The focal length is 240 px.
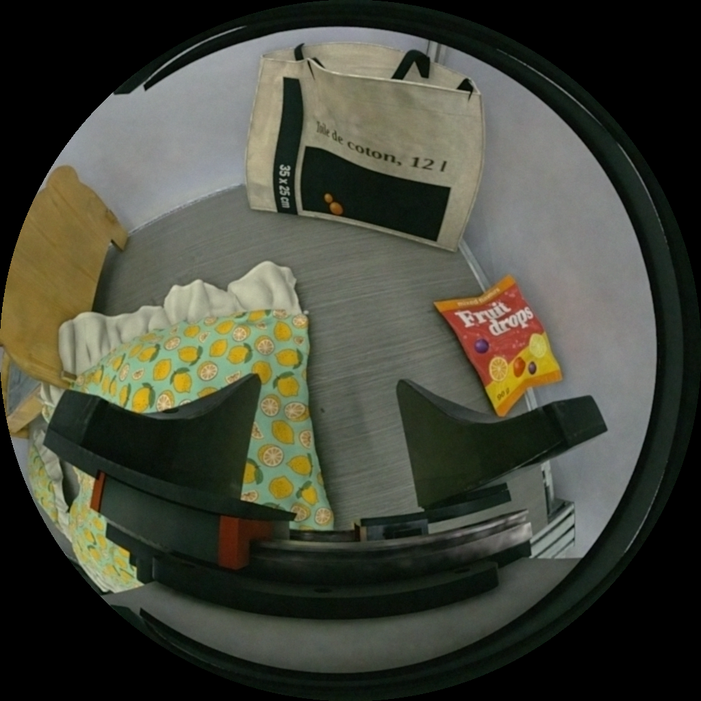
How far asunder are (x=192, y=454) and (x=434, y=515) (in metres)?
0.08

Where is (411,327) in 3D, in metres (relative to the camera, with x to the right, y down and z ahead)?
(0.072, -0.027, 0.278)

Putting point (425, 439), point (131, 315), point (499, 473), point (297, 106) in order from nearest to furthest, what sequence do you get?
1. point (499, 473)
2. point (425, 439)
3. point (297, 106)
4. point (131, 315)

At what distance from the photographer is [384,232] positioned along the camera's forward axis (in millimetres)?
327

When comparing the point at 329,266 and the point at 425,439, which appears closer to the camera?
the point at 425,439

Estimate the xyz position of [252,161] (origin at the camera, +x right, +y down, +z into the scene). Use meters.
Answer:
(-0.147, -0.286, 0.266)

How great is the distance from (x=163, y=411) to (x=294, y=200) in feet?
1.14

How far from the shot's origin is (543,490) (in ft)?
0.69

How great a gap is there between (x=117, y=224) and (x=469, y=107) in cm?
64.5

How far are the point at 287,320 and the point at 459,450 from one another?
22.1 cm

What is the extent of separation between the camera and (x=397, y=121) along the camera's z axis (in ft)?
0.45

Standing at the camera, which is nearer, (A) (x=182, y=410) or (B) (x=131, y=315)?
(A) (x=182, y=410)

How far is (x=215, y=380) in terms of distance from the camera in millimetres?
192

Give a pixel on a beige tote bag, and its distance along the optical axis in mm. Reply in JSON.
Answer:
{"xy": [350, 131], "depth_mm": 171}

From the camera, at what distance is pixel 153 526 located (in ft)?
0.07

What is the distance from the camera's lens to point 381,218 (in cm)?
29.8

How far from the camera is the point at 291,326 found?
25.2 centimetres

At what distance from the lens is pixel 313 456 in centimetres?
20.7
